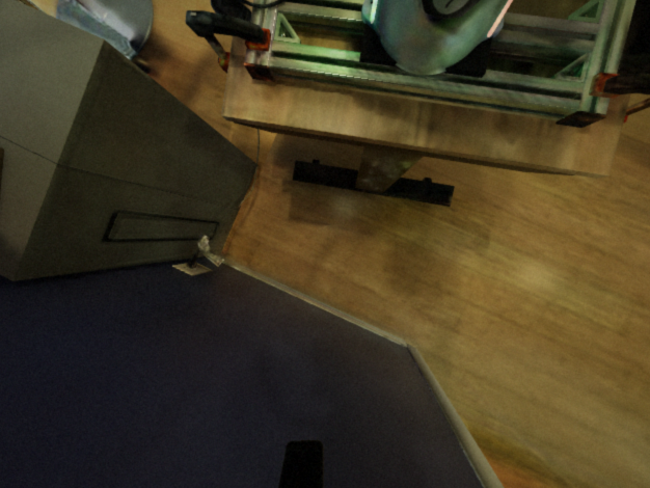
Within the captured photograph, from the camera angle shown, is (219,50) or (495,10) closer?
(495,10)

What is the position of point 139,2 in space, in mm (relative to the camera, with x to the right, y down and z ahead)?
(-865, -1127, 1257)

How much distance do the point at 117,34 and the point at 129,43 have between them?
0.065 m

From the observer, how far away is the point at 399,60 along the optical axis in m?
0.368

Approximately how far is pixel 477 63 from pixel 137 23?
1.611m

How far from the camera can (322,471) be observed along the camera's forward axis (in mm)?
77

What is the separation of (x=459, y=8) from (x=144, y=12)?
161.9 centimetres

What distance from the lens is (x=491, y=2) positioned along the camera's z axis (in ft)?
0.952

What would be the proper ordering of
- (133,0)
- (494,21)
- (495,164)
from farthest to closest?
(133,0), (495,164), (494,21)

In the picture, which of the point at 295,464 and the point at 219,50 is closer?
the point at 295,464

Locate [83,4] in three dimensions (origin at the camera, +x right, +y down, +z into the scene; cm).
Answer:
(-106.3, -105.4, 118.5)

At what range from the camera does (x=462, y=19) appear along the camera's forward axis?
29.4 cm

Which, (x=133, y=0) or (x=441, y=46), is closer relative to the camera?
(x=441, y=46)

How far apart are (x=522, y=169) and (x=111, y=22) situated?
1801 millimetres

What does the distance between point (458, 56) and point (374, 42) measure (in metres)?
0.114

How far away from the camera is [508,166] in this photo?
0.462 m

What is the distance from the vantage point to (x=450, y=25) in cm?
30.1

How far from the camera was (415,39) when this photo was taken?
330 mm

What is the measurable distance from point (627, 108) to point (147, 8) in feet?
5.832

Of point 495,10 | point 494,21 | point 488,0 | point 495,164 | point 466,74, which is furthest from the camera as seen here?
point 495,164

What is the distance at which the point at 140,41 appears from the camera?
1263 millimetres

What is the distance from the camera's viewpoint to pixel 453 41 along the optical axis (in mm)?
324

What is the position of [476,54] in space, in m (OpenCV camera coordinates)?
(0.202, -0.254, 0.363)
